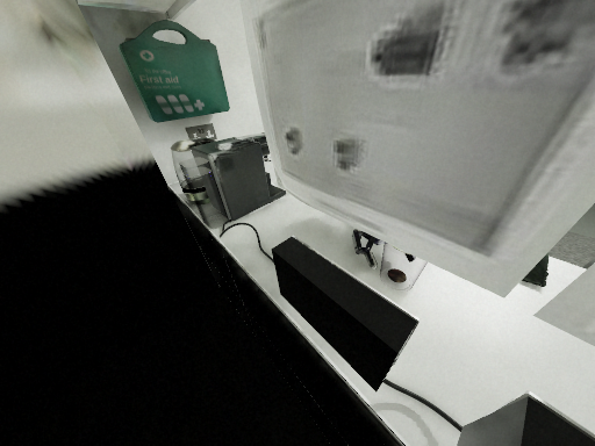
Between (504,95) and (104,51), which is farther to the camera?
(104,51)

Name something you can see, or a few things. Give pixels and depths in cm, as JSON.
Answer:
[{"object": "coffee machine", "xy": [245, 156], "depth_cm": 64.5}, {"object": "water tank", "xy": [199, 174], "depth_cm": 57.6}]

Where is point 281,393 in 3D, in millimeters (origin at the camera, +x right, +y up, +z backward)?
(-81, -882, -1011)

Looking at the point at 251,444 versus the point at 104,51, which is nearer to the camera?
the point at 104,51

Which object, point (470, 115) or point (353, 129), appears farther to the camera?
point (353, 129)

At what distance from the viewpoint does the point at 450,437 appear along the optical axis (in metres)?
0.261

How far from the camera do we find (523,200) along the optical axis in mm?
77

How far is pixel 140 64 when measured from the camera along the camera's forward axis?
0.734 m

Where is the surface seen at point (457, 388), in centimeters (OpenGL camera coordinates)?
(24.6, -25.5, -30.0)

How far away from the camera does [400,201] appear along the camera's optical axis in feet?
0.377

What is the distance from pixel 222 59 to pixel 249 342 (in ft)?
5.217

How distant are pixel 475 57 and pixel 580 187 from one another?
5.7cm

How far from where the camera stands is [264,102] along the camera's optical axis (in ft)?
0.552

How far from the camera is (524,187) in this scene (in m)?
0.075

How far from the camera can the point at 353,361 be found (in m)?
0.186

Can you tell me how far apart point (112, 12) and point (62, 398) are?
185.3cm

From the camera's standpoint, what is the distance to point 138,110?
85.5 cm

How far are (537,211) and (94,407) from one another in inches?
69.84
